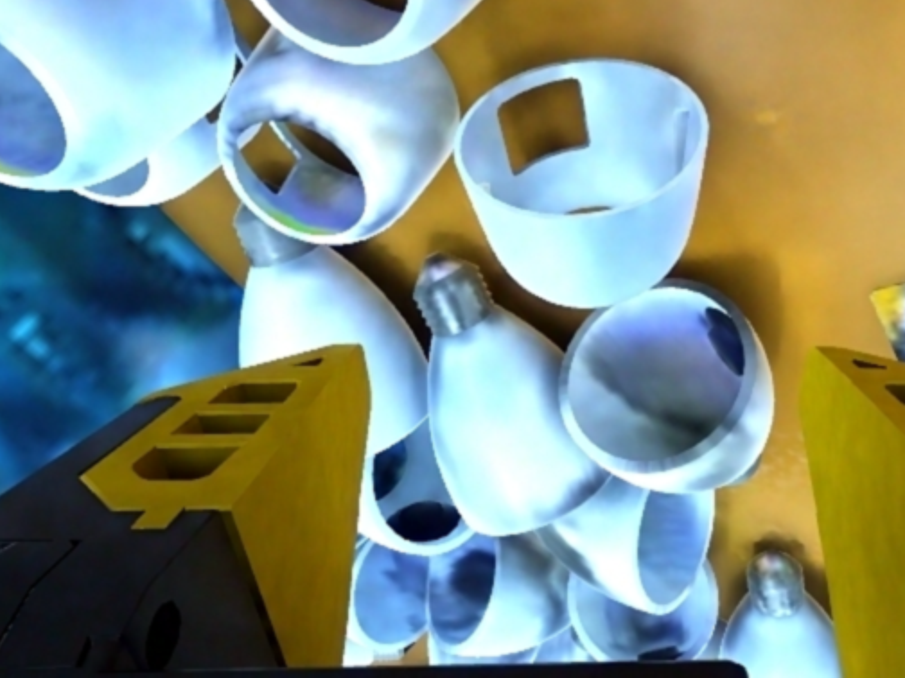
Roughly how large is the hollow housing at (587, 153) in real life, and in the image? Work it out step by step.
True size: about 7.3 cm
Edge pixels: (549, 64), (646, 291)
Size in pixels = sqrt((646 - 549)^2 + (291 - 64)^2) = 247 px
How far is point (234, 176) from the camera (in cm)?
22.9
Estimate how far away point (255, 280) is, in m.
0.280
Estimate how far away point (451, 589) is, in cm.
41.5
